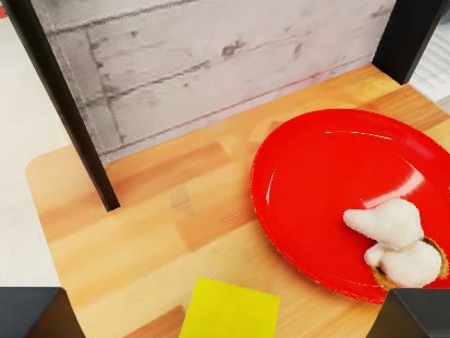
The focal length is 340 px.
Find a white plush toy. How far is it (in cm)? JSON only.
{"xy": [418, 253], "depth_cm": 22.2}
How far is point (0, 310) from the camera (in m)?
0.046
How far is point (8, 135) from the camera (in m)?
1.088
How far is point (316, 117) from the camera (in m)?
0.318
